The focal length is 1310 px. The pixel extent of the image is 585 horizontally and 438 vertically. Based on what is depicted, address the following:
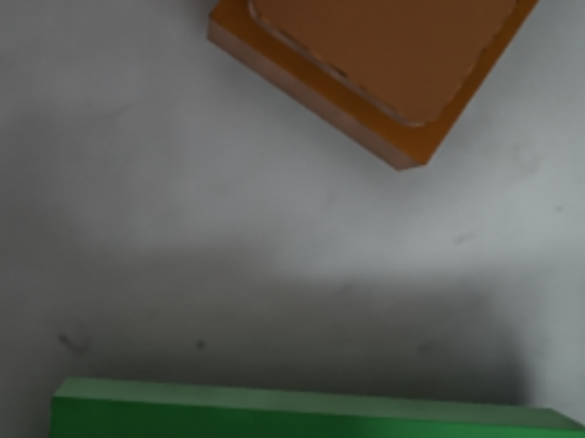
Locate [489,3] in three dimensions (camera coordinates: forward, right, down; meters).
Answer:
(0.154, 0.023, -0.025)

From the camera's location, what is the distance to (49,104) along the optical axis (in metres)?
0.174

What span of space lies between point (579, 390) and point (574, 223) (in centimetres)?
2.3

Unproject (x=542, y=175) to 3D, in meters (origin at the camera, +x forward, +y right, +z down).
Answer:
(0.179, 0.034, -0.006)

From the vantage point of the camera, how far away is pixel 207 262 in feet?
0.576

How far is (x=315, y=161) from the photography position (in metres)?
0.177

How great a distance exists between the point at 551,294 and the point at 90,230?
0.063 meters

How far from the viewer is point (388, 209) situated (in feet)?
0.583

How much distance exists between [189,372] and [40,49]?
0.156 feet

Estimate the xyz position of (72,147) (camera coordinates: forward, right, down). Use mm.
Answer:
(174, -29, -10)

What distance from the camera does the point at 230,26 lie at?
0.514 ft

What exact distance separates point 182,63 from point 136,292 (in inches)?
1.23

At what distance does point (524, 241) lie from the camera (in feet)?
0.588

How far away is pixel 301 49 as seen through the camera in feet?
0.504

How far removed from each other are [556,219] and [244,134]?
4.4cm

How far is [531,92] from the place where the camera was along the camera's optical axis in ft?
0.588

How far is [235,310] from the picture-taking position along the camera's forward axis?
0.176m
